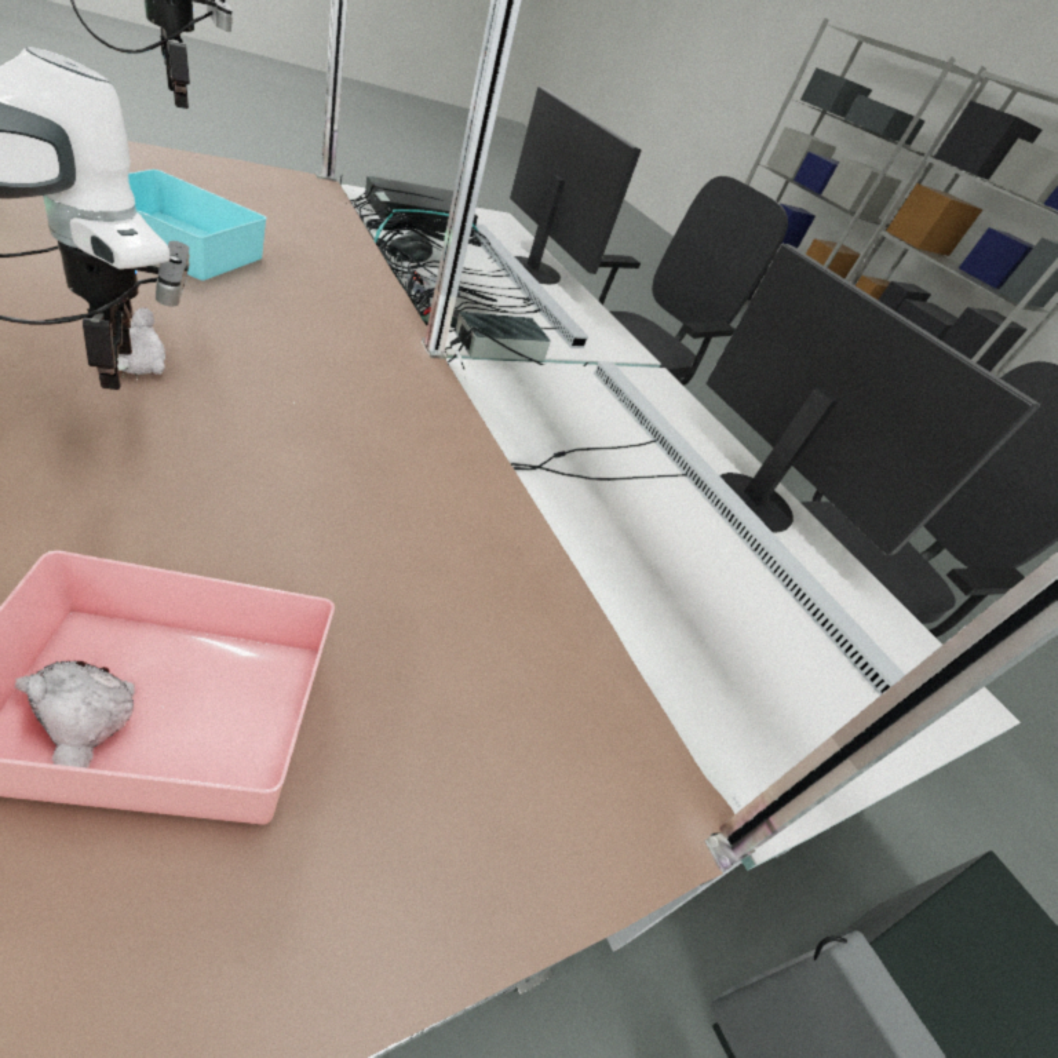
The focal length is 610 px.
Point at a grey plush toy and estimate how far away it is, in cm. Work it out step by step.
Location: (73, 723)
Endpoints: (63, 661), (102, 742)
Size in pixels = sqrt((102 - 63)**2 + (742 - 661)**2) = 90 px
Real size ~ 9.3 cm
Distance from the camera = focal length * real size / size in pixels = 610 * 9.3 / 90 = 63.0 cm
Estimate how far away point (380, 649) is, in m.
0.851
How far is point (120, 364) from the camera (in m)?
1.065
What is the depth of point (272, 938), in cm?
58.6
